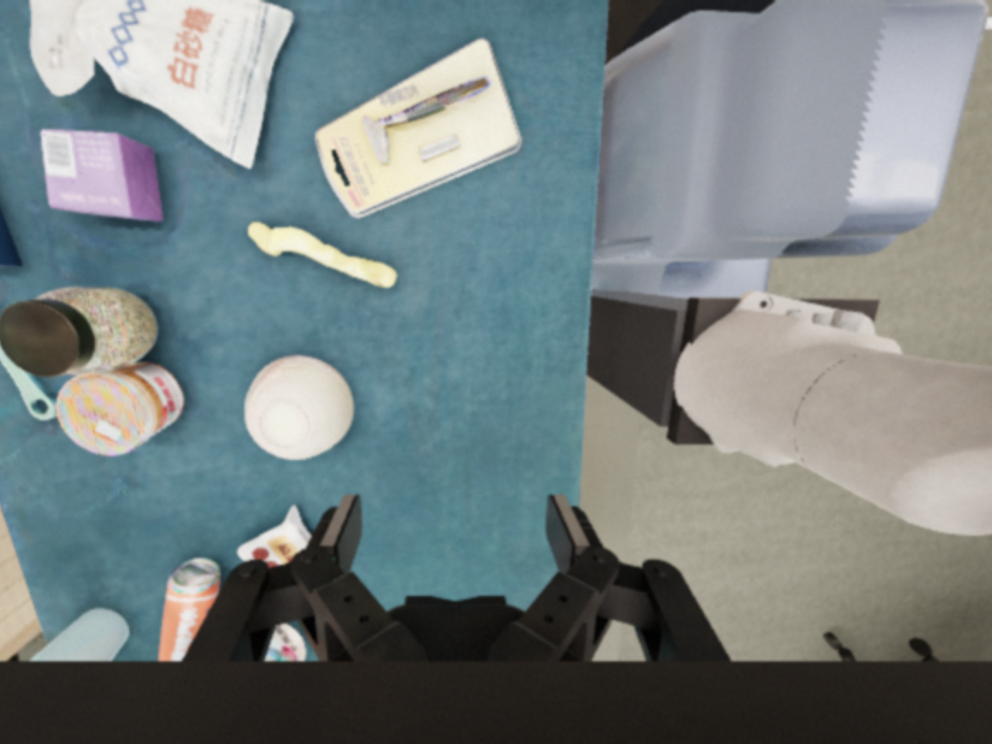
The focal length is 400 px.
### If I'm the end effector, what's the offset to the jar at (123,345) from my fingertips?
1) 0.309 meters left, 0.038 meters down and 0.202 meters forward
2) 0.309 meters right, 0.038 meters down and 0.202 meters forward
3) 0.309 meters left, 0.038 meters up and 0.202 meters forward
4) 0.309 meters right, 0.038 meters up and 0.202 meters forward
3

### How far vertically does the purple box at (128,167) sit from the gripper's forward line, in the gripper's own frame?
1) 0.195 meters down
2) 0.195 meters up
2

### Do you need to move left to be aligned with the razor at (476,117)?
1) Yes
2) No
2

